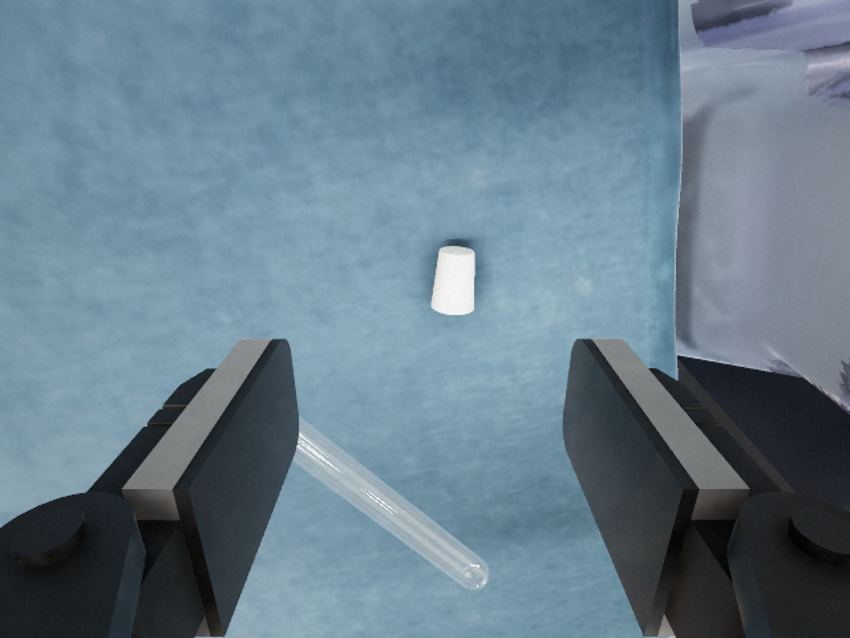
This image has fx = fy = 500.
Q1. If the gripper were to line up with the spot at pixel (117, 416), would it shift left or right?
A1. That's left.

Q2. To center the glass test tube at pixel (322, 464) on the gripper's axis, what sideways and vertical motion is required?
A2. It needs 5.5 cm to the left and 13.0 cm down.

Q3. Are my finger tips less than 10 cm off from the white stopper?
A3. no

Q4. Going 34 cm along the direction the fingers point: short of the glass test tube still?
A4. no

Q5. Is the fingertip distance to the spot at pixel (518, 598) shorter than 70 cm?
A5. yes

